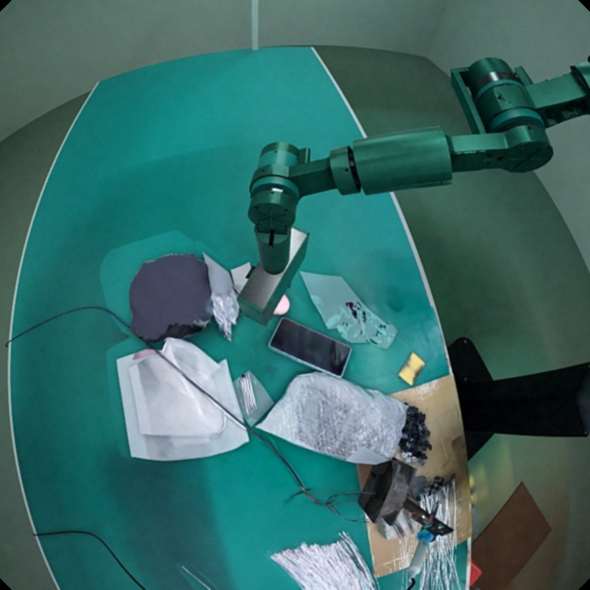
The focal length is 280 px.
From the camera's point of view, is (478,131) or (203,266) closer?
(478,131)

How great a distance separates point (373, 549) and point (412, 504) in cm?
18.6

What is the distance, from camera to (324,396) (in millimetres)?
523

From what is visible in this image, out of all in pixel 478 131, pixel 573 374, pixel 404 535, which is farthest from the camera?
pixel 573 374

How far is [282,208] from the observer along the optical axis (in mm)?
273

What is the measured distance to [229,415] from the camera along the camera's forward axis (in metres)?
0.513

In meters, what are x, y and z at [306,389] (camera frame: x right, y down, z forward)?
(0.022, 0.186, 0.532)

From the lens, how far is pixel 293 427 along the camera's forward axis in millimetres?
506

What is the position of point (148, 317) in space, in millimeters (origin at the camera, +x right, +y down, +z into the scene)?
(-308, 48, 538)

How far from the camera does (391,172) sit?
0.749 ft

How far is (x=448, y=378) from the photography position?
0.577m

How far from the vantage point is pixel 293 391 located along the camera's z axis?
532 mm

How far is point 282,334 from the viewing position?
0.574m

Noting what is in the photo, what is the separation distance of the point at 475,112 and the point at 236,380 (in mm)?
584

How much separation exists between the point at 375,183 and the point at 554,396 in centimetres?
66.2

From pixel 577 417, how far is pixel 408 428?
426mm

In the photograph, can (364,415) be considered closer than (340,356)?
Yes
